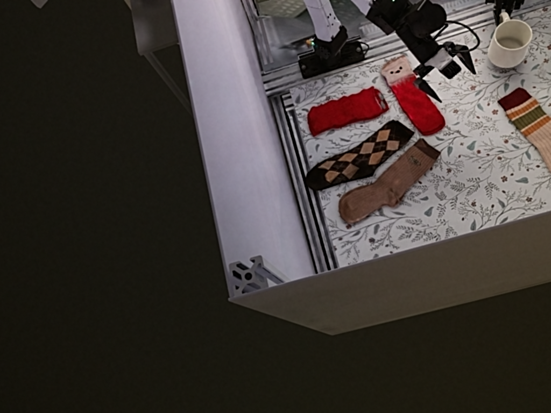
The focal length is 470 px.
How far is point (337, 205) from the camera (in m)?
1.353
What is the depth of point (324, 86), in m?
1.471
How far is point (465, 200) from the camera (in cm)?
128.6
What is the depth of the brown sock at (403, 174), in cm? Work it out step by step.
True size ≈ 33.3 cm
Edge pixels: (343, 219), (437, 150)
Size in the image = √((437 - 343)² + (219 - 150)²) = 117 px
Depth = focal length × true size / size in the image = 470 × 33.3 / 117 = 133.8 cm
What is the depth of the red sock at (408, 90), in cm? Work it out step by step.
True size ≈ 26.7 cm
Edge pixels: (389, 60), (435, 133)
Size in the image = √((435 - 389)² + (133 - 60)²) = 86 px
Depth = focal length × true size / size in the image = 470 × 26.7 / 86 = 145.9 cm
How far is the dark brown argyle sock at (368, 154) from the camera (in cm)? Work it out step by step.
True size ≈ 33.5 cm
Edge pixels: (311, 189), (411, 130)
Size in the image = √((411 - 311)² + (189 - 130)²) = 116 px
Depth = focal length × true size / size in the image = 470 × 33.5 / 116 = 135.7 cm
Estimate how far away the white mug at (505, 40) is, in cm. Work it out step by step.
True size ≈ 9.7 cm
Edge pixels: (492, 36), (528, 48)
Size in the image = √((528 - 492)² + (48 - 36)²) = 38 px
Depth = focal length × true size / size in the image = 470 × 9.7 / 38 = 120.0 cm
